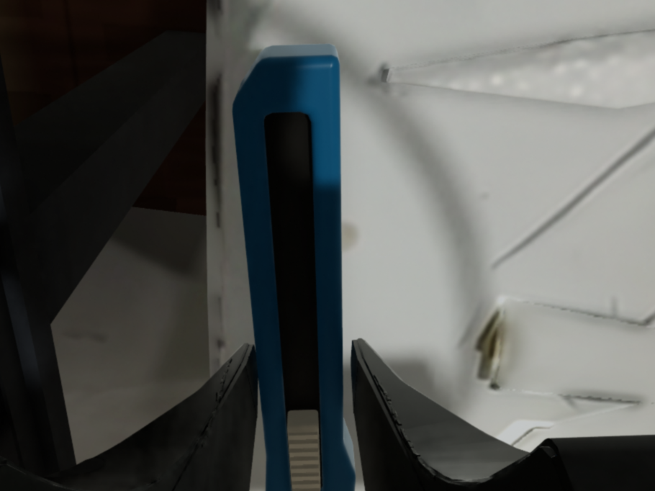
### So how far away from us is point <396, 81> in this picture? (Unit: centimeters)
13.5

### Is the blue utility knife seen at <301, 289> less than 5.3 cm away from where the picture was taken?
No.

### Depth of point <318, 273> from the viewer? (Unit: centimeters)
12.0

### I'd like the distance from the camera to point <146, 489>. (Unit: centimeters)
6.1

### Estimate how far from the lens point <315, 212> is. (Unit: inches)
4.4

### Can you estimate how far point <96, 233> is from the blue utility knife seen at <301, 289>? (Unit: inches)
7.5

